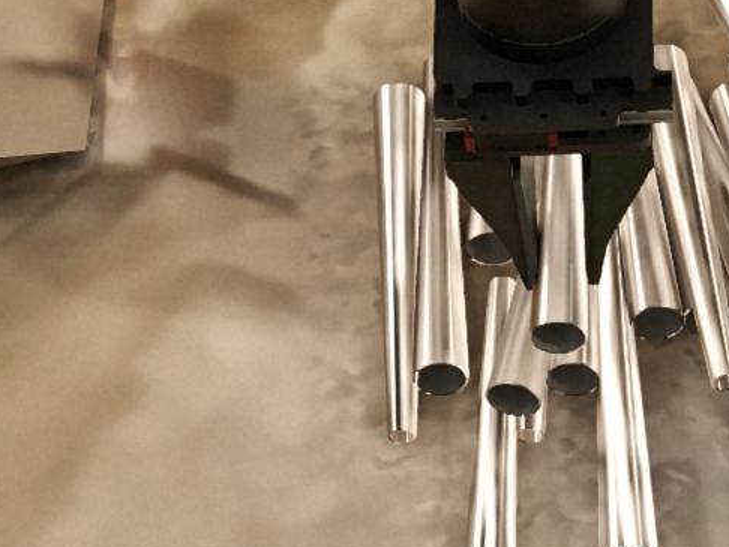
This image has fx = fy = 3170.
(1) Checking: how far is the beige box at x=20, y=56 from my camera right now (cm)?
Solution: 128.5 cm.
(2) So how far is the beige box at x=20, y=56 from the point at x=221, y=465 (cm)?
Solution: 22.0 cm.
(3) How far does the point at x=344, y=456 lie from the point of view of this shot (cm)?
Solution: 115.6 cm.
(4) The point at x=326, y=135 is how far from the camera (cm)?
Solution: 124.8 cm.
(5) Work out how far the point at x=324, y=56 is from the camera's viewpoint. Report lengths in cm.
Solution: 127.4 cm.
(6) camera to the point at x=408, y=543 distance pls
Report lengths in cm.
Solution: 112.9 cm.
